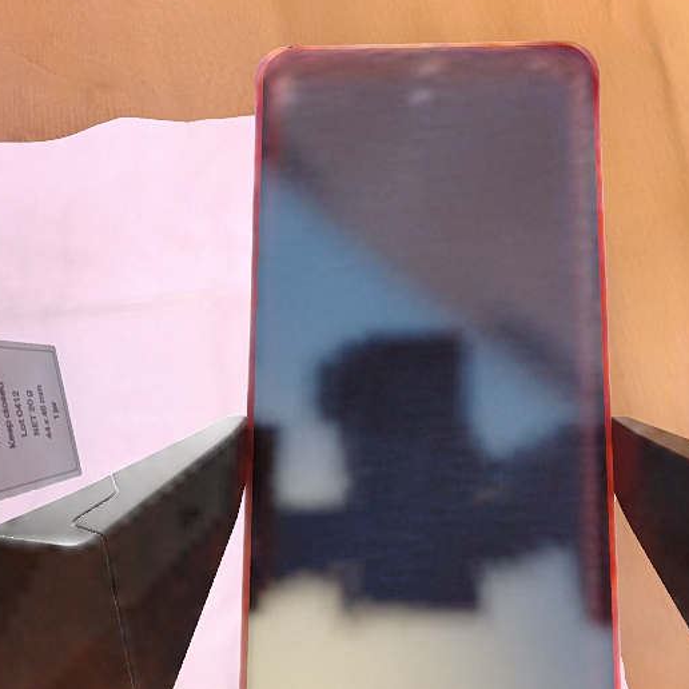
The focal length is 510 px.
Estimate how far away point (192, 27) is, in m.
0.184
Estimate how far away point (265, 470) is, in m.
0.106
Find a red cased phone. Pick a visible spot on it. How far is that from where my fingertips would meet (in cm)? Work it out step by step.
Where the fingertips would meet: at (417, 439), depth: about 11.2 cm
Red cased phone: at (389, 253), depth: about 11.0 cm
Forward = object depth - fingertip depth = 11.0 - 11.2 = -0.2 cm
Right of the fingertips: about -0.6 cm
Down from the fingertips: about -4.0 cm
Distance = sqrt(forward^2 + right^2 + down^2) = sqrt((-0.2)^2 + (-0.6)^2 + (-4.0)^2) = 4.0 cm
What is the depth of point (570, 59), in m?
0.112
